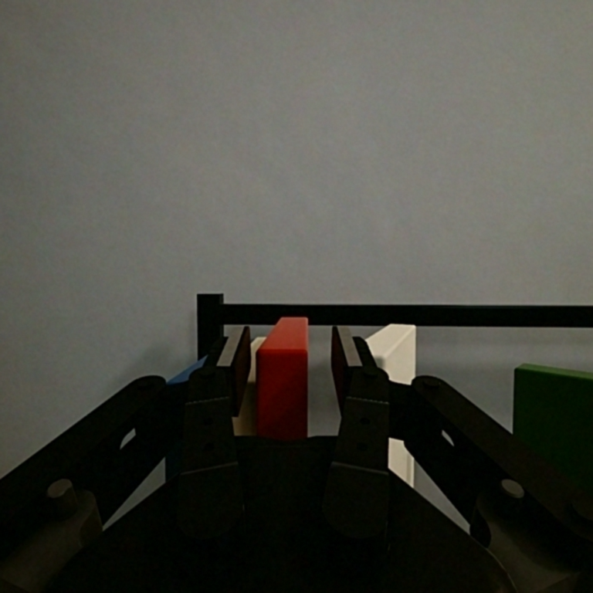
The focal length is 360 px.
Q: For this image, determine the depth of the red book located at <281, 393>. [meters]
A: The red book located at <281, 393> sits about 0.16m away.
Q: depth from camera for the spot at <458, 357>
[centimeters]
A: Around 38cm.
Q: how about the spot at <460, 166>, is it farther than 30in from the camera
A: No.
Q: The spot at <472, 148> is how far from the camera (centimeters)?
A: Maybe 37cm.
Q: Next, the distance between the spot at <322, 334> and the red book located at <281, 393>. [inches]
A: ~9in
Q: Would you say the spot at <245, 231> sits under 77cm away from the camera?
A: Yes.
